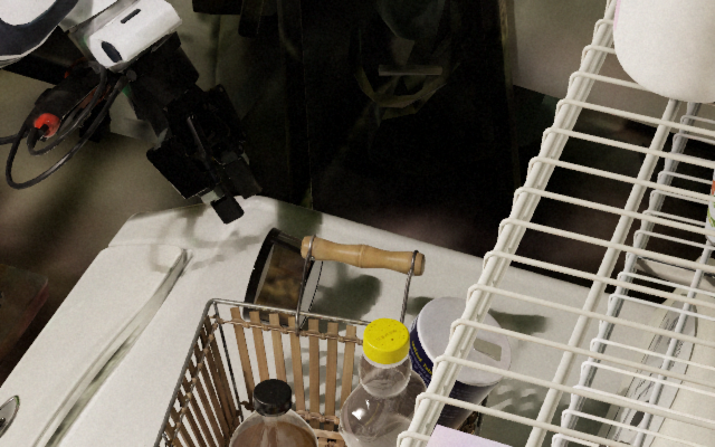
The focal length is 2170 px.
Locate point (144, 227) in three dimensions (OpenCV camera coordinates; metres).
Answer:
(-0.214, 0.004, 2.174)

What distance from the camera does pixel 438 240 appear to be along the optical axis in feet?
11.29

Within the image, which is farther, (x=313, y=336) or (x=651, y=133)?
(x=651, y=133)

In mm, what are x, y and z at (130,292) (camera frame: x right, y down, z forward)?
(-216, 65, 2061)

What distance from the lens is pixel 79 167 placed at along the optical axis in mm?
3557

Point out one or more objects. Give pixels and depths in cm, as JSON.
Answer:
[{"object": "white machine", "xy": [56, 352], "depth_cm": 202.9}, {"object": "slatted basket", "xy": [410, 262], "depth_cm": 186.2}]

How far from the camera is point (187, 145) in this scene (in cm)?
195.5

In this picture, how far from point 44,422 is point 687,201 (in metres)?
1.76

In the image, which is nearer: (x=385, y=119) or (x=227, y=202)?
(x=227, y=202)

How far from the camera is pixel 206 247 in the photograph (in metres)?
2.07

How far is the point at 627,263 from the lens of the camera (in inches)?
63.30

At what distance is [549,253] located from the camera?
342.3 cm

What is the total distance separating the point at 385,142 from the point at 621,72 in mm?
420

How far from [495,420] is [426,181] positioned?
165.9 cm

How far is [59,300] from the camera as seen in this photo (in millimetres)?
3320

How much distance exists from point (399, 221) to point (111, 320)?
1475 millimetres

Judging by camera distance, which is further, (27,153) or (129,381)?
(27,153)

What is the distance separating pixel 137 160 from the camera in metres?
3.57
